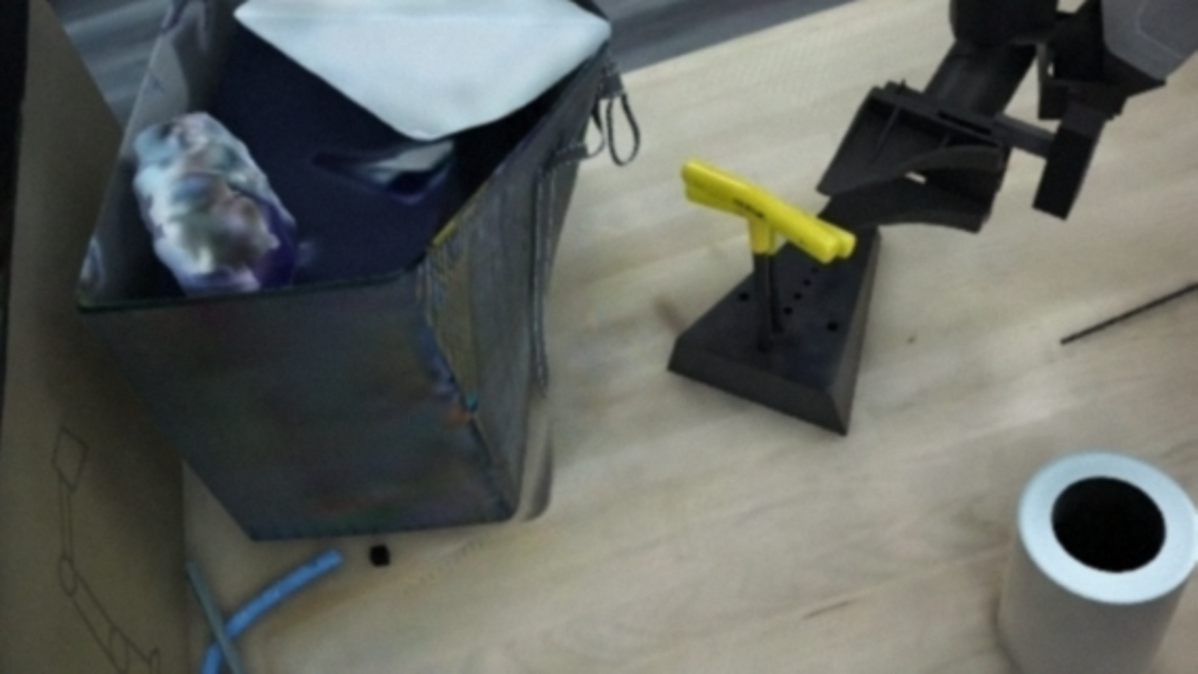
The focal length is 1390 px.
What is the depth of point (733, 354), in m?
1.07
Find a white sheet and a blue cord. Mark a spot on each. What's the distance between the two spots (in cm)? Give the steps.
White sheet: at (508, 55), depth ≈ 95.0 cm
Blue cord: at (268, 597), depth ≈ 106.0 cm
Gap across the image ≈ 43.5 cm
Depth gap = 106.0 - 95.0 = 11.0 cm
Total distance = √(gap across the image² + depth gap²) = √(43.5² + 11.0²) = 44.9 cm
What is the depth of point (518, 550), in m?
1.06
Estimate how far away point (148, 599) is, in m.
1.00
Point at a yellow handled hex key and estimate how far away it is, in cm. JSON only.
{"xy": [756, 199], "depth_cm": 93.8}
